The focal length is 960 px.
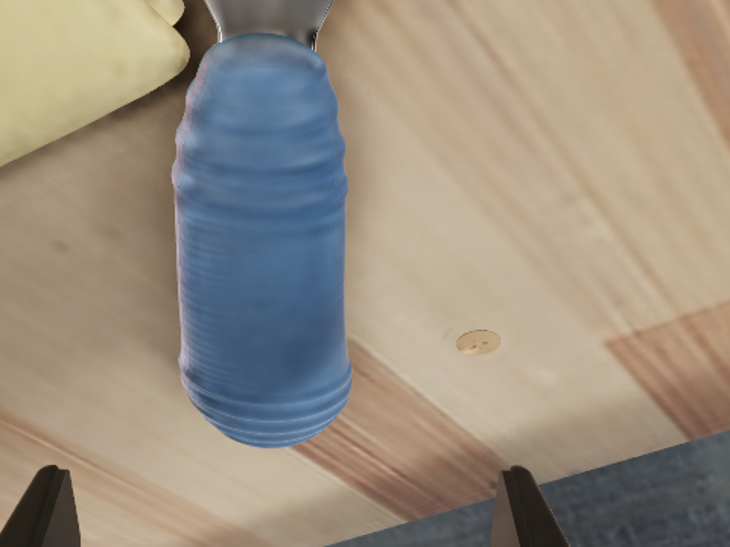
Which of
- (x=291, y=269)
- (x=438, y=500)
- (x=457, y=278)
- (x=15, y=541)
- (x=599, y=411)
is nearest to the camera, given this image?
(x=15, y=541)

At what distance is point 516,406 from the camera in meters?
0.170

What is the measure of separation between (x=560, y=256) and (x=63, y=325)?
0.076 meters

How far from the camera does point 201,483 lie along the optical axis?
19.1 cm

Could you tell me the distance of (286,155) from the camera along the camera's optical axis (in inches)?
3.87

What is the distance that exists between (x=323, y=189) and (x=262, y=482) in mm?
103

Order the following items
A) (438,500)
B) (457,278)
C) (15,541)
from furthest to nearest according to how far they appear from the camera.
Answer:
(438,500)
(457,278)
(15,541)

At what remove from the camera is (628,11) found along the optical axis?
10.3cm

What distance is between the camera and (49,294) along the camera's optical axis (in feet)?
0.457

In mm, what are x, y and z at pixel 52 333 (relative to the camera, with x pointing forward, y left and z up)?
(148, 49, -9)

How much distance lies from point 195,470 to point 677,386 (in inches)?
3.56

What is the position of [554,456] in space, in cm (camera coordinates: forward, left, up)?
(18.6, -3.6, -3.5)

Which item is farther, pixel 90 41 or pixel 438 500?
pixel 438 500

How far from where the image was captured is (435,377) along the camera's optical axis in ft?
0.531

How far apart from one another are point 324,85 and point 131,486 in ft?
0.399

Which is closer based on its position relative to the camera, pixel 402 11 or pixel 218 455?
pixel 402 11

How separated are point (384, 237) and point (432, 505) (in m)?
0.089

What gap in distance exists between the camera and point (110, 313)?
0.144m

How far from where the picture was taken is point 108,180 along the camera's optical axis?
0.396ft

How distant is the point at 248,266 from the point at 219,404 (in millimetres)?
34

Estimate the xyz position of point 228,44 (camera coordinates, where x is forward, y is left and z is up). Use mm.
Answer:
(93, 13, 23)

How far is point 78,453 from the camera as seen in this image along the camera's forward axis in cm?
17.9

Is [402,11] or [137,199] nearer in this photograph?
[402,11]
